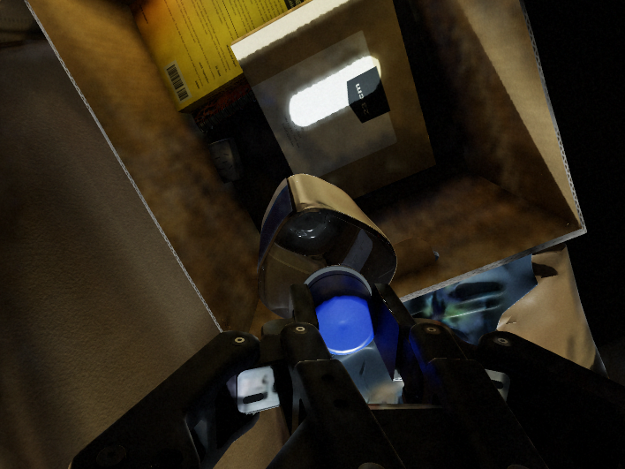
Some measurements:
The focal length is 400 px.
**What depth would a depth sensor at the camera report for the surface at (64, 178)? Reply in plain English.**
The image puts the surface at (64, 178) at a depth of 323 mm.

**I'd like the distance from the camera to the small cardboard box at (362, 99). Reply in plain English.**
Seen from the camera, the small cardboard box at (362, 99) lies at a depth of 457 mm.

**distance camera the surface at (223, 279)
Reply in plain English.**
The estimated depth of the surface at (223, 279) from the camera is 416 mm.

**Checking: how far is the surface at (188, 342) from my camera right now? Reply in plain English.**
Along the camera's viewing axis, the surface at (188, 342) is 392 mm out.

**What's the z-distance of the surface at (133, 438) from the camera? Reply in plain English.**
From the lens, the surface at (133, 438) is about 75 mm away.

